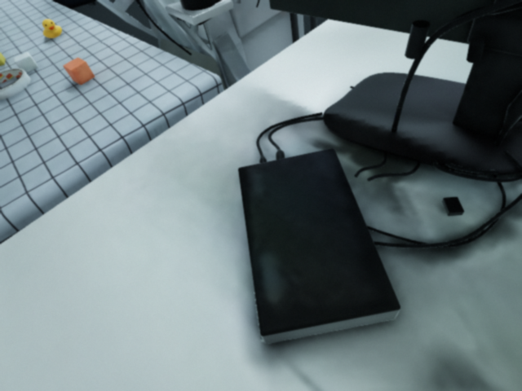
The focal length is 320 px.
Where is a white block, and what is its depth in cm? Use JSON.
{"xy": [26, 62], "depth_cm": 70.8}
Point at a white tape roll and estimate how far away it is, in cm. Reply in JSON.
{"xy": [24, 79], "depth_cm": 67.2}
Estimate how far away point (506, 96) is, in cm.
32.6
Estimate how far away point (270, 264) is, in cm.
29.5
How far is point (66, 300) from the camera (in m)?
0.34
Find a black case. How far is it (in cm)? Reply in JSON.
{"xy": [315, 256], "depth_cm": 29.4}
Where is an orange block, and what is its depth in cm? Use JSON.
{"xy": [82, 72], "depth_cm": 63.8}
